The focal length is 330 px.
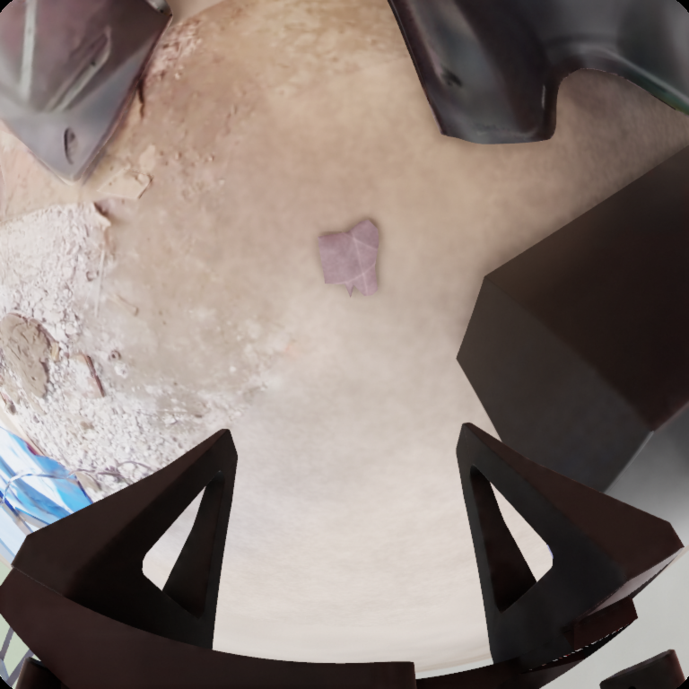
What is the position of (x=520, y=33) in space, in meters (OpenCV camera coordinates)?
(0.160, -0.283, 0.172)

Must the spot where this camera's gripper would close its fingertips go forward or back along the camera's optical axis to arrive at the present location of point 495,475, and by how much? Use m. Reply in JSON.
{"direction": "back", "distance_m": 0.031}

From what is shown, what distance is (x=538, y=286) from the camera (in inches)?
8.48

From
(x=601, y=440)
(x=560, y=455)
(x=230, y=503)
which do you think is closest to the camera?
(x=230, y=503)

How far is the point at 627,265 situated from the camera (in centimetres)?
16.4

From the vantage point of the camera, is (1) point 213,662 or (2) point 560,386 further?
(2) point 560,386

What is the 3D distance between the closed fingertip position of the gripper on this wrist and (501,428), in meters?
0.160

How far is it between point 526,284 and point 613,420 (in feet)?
0.452

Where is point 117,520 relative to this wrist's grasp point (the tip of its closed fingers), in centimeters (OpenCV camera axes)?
(-4.5, 0.1, -6.0)

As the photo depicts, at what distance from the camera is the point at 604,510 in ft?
0.145

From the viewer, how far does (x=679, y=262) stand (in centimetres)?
13.0

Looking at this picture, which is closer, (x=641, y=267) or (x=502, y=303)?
(x=641, y=267)

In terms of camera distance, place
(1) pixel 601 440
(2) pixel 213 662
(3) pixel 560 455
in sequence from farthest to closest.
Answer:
(3) pixel 560 455 → (1) pixel 601 440 → (2) pixel 213 662

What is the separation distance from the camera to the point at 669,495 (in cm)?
13.1

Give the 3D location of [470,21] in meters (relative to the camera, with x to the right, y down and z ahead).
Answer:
(0.099, -0.254, 0.157)

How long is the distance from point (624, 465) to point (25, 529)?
1.207m

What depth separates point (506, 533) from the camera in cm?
8.0

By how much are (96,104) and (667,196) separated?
516mm

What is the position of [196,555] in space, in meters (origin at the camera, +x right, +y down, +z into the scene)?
(-0.044, 0.063, 0.078)

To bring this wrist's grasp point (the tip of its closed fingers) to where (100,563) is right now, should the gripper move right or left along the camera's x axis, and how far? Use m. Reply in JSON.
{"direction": "left", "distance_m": 0.043}

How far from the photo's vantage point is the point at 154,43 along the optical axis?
172 millimetres

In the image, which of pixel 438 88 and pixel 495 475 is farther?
pixel 438 88

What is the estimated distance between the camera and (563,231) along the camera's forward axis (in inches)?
9.65

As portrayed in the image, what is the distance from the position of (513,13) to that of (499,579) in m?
0.387

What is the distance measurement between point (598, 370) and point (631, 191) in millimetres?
238

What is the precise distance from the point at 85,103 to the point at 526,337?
0.411 m

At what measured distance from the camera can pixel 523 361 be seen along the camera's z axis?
0.204m
